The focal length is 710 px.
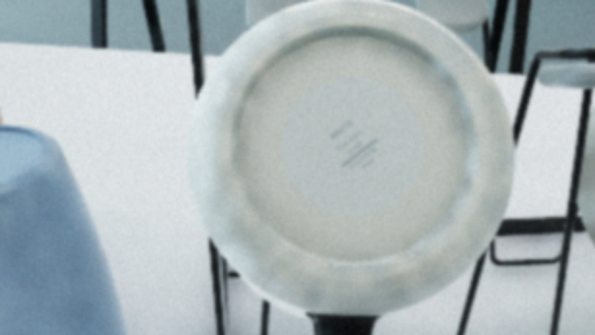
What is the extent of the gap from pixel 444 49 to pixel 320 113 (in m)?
0.036

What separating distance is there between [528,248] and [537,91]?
20.9cm

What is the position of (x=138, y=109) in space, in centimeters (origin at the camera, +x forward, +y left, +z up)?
(53.5, 11.8, 4.3)

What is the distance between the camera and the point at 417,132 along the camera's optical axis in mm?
186

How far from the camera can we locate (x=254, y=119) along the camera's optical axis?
18.7 cm

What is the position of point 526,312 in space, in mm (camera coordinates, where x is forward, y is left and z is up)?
(341, -111, -70)

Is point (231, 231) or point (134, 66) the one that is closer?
point (231, 231)

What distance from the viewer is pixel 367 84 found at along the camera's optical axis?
0.188 metres

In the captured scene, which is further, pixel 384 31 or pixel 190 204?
pixel 190 204

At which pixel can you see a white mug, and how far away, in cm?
(347, 215), 18.1 cm

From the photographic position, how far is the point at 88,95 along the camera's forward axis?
55.6 centimetres

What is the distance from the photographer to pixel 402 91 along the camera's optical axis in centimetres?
18.8

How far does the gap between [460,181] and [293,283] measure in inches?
1.98

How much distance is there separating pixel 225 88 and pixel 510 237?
0.256m

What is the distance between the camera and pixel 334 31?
0.190 meters

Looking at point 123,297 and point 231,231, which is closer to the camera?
point 231,231

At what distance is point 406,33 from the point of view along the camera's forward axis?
0.617 ft

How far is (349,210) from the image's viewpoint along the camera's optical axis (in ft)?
0.595
